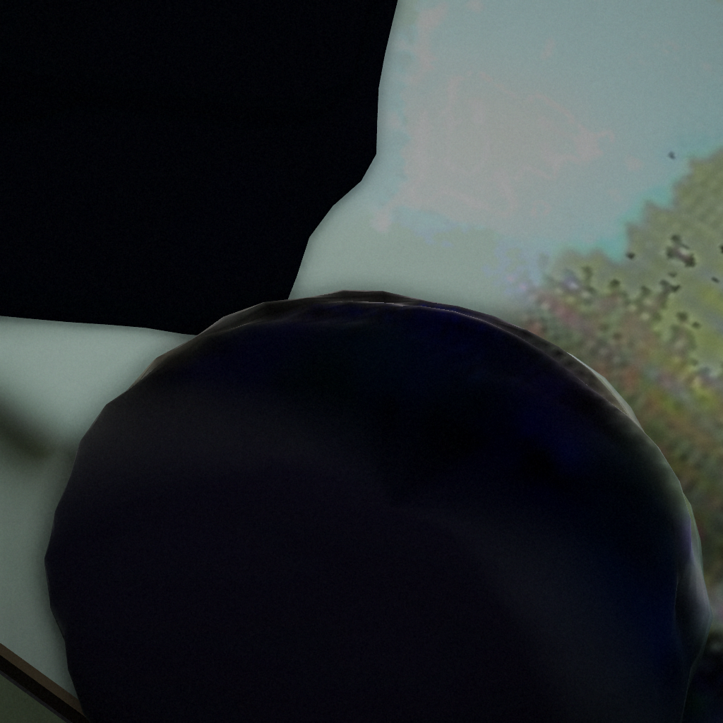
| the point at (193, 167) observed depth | 69.4 cm |
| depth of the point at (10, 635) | 62.5 cm |
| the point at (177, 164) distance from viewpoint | 69.4 cm |
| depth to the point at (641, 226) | 69.4 cm |
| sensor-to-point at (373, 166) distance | 70.0 cm |
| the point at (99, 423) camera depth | 63.9 cm |
